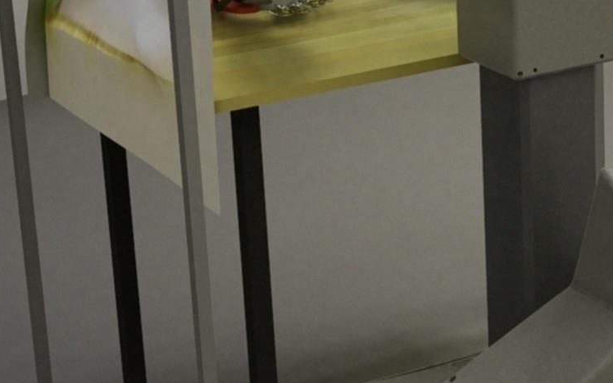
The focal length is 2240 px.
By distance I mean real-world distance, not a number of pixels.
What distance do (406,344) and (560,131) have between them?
1.082m

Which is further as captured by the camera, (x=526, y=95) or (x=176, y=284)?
(x=176, y=284)

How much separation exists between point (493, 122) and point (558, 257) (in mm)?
207

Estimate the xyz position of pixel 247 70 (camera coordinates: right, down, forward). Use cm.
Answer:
(-8.1, -16.6, 309.6)

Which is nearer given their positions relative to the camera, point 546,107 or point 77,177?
point 546,107

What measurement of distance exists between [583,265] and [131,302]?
0.956m

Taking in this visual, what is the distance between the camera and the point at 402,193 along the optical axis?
15.679 ft

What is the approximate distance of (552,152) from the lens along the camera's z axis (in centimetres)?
302.3

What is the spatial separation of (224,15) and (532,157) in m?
0.607

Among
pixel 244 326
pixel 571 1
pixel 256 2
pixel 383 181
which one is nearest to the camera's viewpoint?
pixel 571 1

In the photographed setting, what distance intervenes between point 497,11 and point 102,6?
667 millimetres

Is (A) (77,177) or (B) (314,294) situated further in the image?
(A) (77,177)

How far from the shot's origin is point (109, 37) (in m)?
3.281

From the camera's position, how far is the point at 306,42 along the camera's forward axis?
3.217 metres

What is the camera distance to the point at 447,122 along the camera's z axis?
205.53 inches

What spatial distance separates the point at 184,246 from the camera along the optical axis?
4.559 m

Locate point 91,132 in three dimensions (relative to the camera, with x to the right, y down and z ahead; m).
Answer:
(-0.510, -0.140, 5.307)

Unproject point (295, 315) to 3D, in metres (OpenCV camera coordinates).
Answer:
(-0.021, 0.231, 4.186)

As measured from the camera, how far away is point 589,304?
9.659 ft

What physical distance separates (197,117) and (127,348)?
77.0cm

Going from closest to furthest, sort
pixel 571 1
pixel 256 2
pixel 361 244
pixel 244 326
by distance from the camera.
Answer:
1. pixel 571 1
2. pixel 256 2
3. pixel 244 326
4. pixel 361 244

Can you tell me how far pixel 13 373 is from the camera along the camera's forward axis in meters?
4.009

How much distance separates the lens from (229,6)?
3.337 metres
